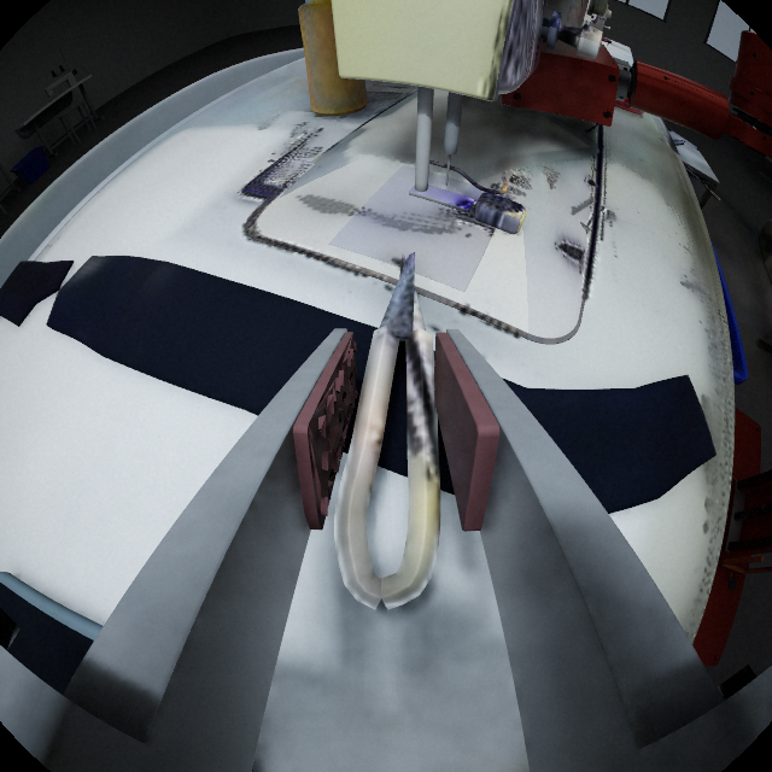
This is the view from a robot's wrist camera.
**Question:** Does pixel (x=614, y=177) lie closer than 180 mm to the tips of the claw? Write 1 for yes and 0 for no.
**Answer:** 0

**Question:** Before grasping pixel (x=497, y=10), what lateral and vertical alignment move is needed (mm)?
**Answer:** right 34, then up 122

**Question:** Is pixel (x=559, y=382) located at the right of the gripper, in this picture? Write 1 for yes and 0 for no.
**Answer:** 1

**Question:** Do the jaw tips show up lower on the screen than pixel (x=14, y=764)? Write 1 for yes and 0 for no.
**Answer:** 0

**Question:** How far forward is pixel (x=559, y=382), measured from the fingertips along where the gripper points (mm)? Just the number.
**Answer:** 25

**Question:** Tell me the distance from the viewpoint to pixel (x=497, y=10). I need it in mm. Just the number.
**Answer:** 64

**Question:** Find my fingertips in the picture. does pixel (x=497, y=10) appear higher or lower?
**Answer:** higher

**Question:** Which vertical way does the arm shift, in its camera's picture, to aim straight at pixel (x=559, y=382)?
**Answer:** down

